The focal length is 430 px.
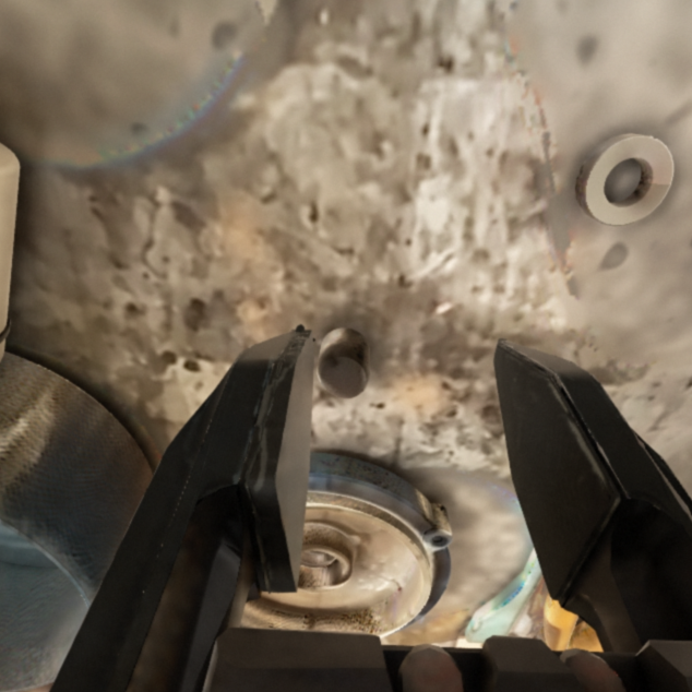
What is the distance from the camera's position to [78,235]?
13.2 cm

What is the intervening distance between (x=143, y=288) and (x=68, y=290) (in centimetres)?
2.4

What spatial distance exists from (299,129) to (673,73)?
94 mm

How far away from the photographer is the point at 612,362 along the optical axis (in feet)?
0.468

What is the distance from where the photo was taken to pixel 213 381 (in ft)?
0.511

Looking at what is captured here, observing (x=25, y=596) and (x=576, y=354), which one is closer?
(x=576, y=354)

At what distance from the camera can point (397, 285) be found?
13.4 cm

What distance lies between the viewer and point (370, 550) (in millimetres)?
189

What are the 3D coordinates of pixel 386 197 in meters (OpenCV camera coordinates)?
(0.012, -0.042, 0.121)

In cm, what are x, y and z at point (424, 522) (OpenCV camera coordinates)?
(3.0, 6.7, 16.3)

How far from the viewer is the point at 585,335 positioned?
0.454 ft

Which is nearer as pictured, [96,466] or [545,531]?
[545,531]

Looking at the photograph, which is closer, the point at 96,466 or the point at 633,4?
the point at 633,4

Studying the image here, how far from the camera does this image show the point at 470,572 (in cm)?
20.2

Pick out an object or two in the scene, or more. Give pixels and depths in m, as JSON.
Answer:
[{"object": "short dark cylinder", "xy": [349, 377], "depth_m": 0.131}, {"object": "small metal ring", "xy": [647, 197], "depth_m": 0.110}]

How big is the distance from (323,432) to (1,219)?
0.114 meters

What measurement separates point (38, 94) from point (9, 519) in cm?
10.9

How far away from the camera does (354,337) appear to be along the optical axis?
137mm
